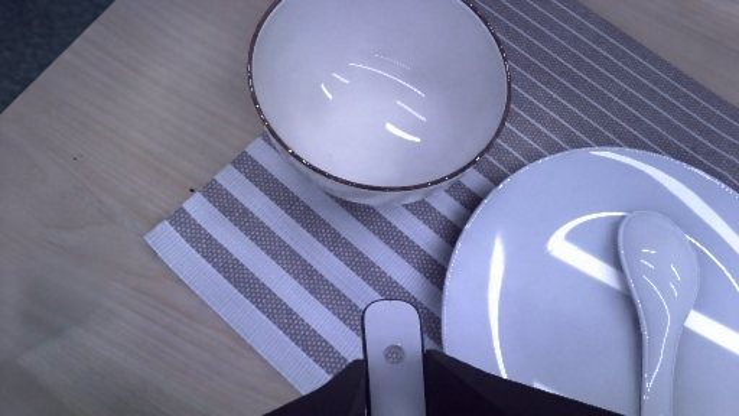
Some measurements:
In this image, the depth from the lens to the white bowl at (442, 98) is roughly 24.3 cm.
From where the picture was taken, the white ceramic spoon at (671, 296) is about 20.8 cm away.
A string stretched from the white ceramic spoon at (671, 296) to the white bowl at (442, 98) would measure 15.0 cm.
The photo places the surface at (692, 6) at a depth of 31.0 cm.
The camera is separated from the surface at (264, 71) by 20.3 cm.
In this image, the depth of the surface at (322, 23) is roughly 22.7 cm.
